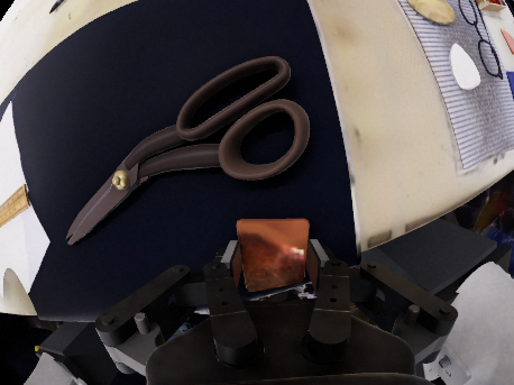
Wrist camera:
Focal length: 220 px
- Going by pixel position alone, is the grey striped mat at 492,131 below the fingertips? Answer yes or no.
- No.
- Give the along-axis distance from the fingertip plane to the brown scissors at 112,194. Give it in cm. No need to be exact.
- Around 1 centimeter to go.
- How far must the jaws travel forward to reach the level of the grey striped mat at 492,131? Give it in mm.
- 24 millimeters in the pointing direction.
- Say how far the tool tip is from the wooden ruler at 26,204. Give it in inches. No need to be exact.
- About 12 inches straight-line.
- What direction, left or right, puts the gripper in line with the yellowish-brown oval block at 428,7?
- Hmm, right.
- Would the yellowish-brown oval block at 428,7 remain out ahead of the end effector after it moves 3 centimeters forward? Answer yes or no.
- no
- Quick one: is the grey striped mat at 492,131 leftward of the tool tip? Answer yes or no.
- no
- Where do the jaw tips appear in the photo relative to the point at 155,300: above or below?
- The jaw tips appear above the point at 155,300 in the photo.
